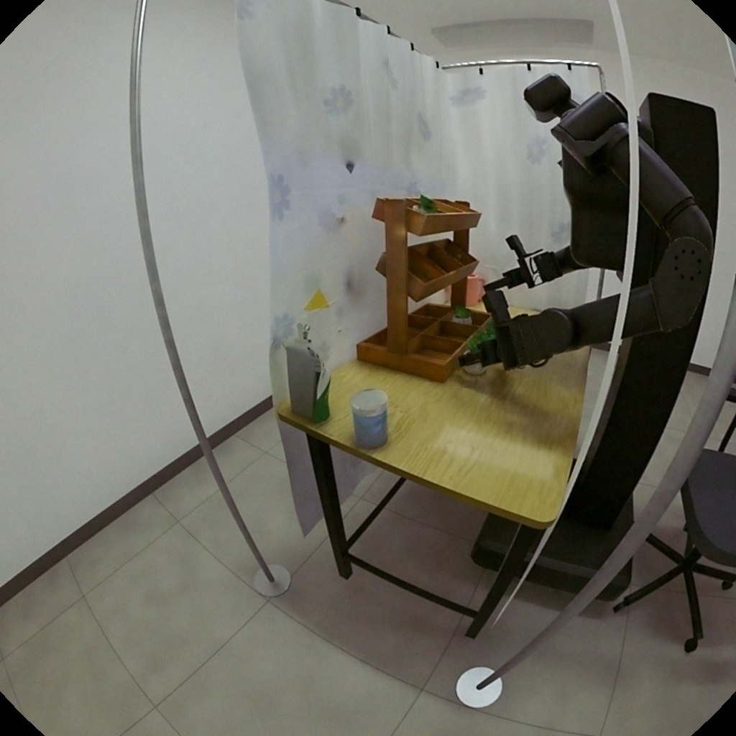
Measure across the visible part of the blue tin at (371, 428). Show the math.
Real size ≈ 6.0 cm
Edges: (354, 430), (388, 428)
Size in pixels = √((388 - 354)² + (430 - 428)²) = 34 px
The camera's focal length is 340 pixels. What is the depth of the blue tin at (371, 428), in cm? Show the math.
Depth = focal length × real size / size in pixels = 340 × 6.0 / 34 = 60.0 cm
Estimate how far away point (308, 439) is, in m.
0.748
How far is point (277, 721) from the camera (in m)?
0.559
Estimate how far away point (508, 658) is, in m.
0.702
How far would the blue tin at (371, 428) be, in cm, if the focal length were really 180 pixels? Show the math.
Depth = focal length × real size / size in pixels = 180 × 6.0 / 34 = 31.8 cm
